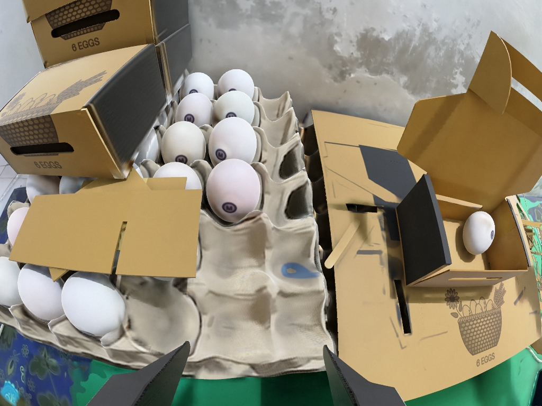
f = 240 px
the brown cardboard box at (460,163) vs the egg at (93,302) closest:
the egg
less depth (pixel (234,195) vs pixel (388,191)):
pixel (234,195)
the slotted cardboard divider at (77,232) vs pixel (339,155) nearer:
the slotted cardboard divider at (77,232)
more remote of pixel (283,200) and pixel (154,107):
pixel (283,200)
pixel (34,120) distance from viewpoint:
9.2 centimetres
